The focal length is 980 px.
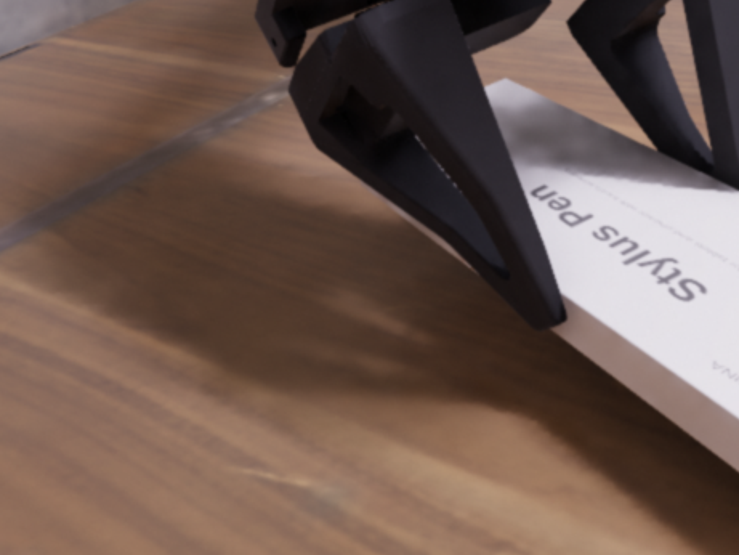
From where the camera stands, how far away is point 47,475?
0.852 feet

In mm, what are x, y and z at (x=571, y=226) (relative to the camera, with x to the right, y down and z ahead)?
(50, -13, 240)

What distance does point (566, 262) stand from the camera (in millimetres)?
228

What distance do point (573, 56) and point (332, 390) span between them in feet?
0.77

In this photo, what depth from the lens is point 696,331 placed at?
7.75 inches

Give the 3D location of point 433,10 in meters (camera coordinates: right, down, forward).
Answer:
(0.013, -0.052, 0.199)

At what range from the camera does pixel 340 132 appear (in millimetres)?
243

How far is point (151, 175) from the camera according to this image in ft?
1.36

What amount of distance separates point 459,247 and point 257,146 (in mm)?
195

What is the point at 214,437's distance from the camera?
0.26 m

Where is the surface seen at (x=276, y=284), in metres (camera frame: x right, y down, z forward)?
(-0.028, 0.003, 0.317)

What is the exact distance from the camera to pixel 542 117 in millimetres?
292

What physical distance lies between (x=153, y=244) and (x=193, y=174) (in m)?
0.06

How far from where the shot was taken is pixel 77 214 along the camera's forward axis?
397 millimetres

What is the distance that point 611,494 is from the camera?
0.673ft
